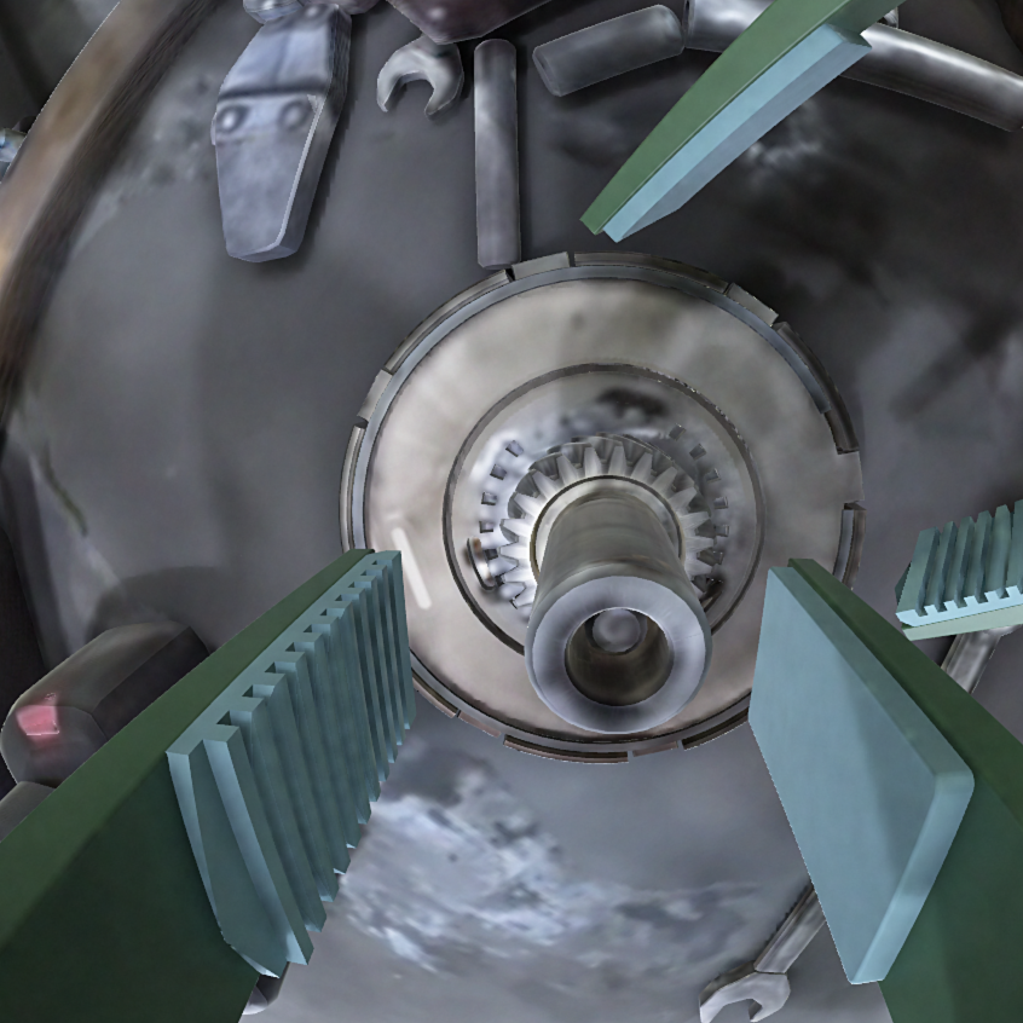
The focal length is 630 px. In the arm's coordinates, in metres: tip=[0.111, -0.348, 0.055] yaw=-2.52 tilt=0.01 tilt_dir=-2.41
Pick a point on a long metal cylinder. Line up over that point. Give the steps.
Long metal cylinder: at (905, 64)
Where the gripper would land: (581, 563)
Error right in the image ≈ 0.084 m
Error up in the image ≈ 0.132 m
Image right, in the arm's axes = (cos(yaw), sin(yaw)) = (cos(-2.52), sin(-2.52)) = (-0.813, -0.582)
Image up, in the arm's axes = (-sin(yaw), cos(yaw)) = (0.582, -0.813)
Move = error right × image right + error up × image up = 0.084 × (-0.813, -0.582) + 0.132 × (0.582, -0.813) = (0.009, -0.156) m
Goal = tip + move = (0.111, -0.348) + (0.009, -0.156) = (0.120, -0.504) m
Length of the move = √(0.009² + (-0.156)²) = 0.156 m
Lined up to begin with (within 0.02 m)? 0.156 ≥ 0.02, so no
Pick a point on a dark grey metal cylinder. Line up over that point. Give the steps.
Dark grey metal cylinder: at (635, 33)
Where the gripper would land: (581, 563)
Error right in the image ≈ 0.010 m
Error up in the image ≈ 0.128 m
Image right, in the arm's axes = (cos(yaw), sin(yaw)) = (cos(-2.52), sin(-2.52)) = (-0.813, -0.582)
Image up, in the arm's axes = (-sin(yaw), cos(yaw)) = (0.582, -0.813)
Move = error right × image right + error up × image up = 0.010 × (-0.813, -0.582) + 0.128 × (0.582, -0.813) = (0.066, -0.110) m
Goal = tip + move = (0.111, -0.348) + (0.066, -0.110) = (0.177, -0.458) m
Length of the move = √(0.066² + (-0.110)²) = 0.128 m
Lined up to begin with (within 0.02 m)? 0.128 ≥ 0.02, so no
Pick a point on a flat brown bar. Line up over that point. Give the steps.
Flat brown bar: at (47, 197)
Where the gripper would land: (581, 563)
Error right in the image ≈ -0.172 m
Error up in the image ≈ 0.108 m
Image right, in the arm's axes = (cos(yaw), sin(yaw)) = (cos(-2.52), sin(-2.52)) = (-0.813, -0.582)
Image up, in the arm's axes = (-sin(yaw), cos(yaw)) = (0.582, -0.813)
Move = error right × image right + error up × image up = -0.172 × (-0.813, -0.582) + 0.108 × (0.582, -0.813) = (0.203, 0.012) m
Goal = tip + move = (0.111, -0.348) + (0.203, 0.012) = (0.314, -0.336) m
Length of the move = √(0.203² + 0.012²) = 0.203 m
Lined up to begin with (within 0.02 m)? 0.203 ≥ 0.02, so no
